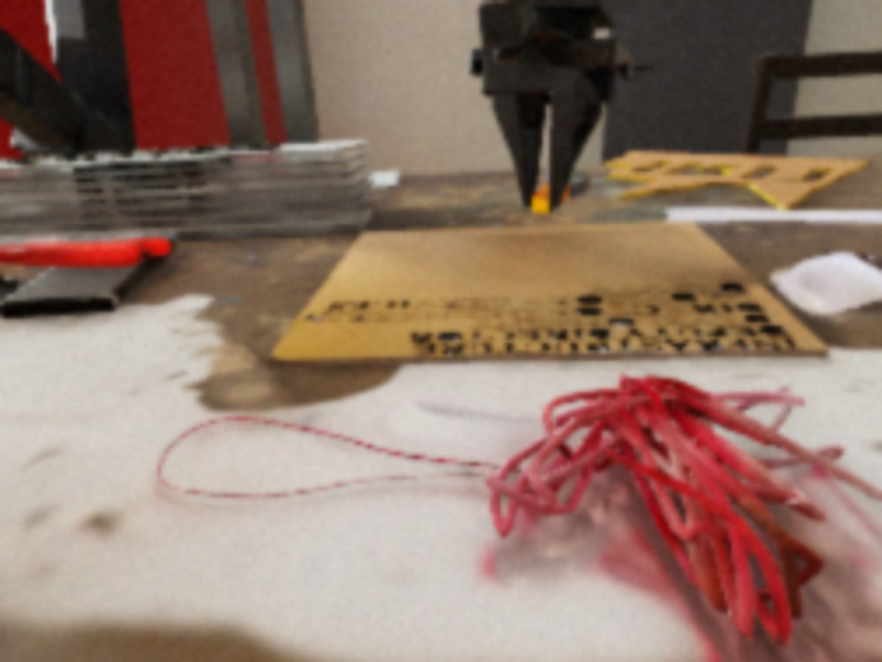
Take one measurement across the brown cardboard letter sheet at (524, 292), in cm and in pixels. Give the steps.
Actual size ≈ 29.1 cm
Edges: (315, 297), (766, 288)
Size in the image = sqrt((766 - 315)^2 + (297 - 288)^2) = 451 px
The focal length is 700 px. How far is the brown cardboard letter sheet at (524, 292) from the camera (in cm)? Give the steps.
Distance = focal length * actual size / size in the image = 700 * 29.1 / 451 = 45.2 cm
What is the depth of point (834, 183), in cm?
74.1
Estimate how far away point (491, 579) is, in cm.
22.5
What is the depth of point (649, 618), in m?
0.21
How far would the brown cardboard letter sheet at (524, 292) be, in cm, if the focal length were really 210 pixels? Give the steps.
Distance = focal length * actual size / size in the image = 210 * 29.1 / 451 = 13.5 cm
